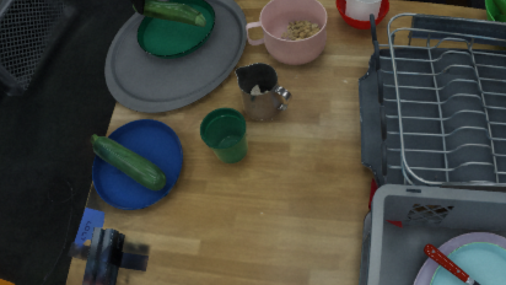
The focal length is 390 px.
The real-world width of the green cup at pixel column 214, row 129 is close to 8 centimeters.
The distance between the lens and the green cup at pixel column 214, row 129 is 67 centimeters.
